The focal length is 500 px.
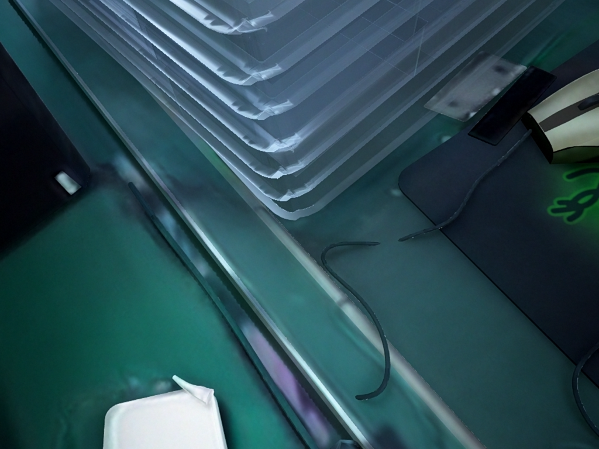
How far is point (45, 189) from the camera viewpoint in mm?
328

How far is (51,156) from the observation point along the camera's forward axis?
318 mm

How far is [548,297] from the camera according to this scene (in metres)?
0.28

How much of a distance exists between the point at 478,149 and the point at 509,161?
0.069ft

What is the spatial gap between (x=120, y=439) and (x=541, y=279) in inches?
9.51

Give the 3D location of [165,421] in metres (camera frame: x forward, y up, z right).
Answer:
(0.245, -0.097, -0.066)

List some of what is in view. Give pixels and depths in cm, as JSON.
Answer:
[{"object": "thin black cable", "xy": [379, 328], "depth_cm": 25.7}]

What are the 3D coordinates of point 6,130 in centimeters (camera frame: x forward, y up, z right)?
(28.6, 5.4, -16.9)

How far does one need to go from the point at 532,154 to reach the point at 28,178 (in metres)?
0.33

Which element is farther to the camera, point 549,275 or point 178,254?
point 178,254

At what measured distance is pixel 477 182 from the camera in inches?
12.63

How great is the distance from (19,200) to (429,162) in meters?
0.27

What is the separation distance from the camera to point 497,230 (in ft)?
1.00

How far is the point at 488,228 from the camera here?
1.004 ft

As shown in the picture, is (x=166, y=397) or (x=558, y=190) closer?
(x=166, y=397)

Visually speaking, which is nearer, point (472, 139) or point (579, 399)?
point (579, 399)

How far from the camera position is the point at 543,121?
0.33 metres

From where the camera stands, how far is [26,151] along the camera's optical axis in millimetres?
303
